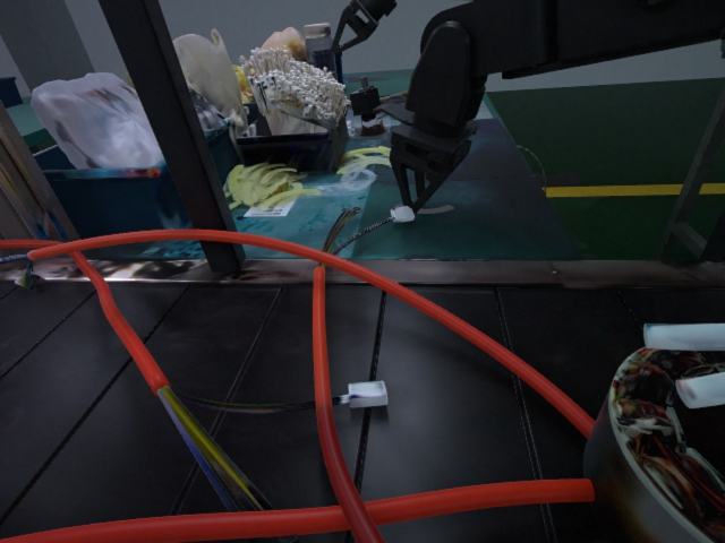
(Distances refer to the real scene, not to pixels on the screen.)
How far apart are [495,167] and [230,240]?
41.3 centimetres

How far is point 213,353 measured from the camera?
32.1 cm

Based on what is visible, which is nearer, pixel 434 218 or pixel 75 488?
pixel 75 488

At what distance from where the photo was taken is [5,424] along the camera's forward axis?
0.920ft

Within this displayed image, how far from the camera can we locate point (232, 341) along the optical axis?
0.33m

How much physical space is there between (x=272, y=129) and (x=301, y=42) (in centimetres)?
50.8

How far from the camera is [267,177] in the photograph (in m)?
0.58

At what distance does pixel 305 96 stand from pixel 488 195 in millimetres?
295

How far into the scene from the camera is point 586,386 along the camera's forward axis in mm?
266

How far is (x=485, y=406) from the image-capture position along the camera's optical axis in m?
0.26

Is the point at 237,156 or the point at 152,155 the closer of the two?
the point at 152,155

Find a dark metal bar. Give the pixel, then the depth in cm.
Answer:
(206, 195), 36.6 cm

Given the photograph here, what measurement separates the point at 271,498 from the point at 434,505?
0.314 feet

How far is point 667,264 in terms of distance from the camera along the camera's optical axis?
36.6 centimetres

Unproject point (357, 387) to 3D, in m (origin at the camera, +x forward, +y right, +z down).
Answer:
(0.264, -0.003, 0.078)

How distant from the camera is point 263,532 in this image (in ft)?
0.56

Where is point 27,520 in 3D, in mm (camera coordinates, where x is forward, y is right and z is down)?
(224, -191, 143)

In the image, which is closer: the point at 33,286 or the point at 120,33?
the point at 120,33
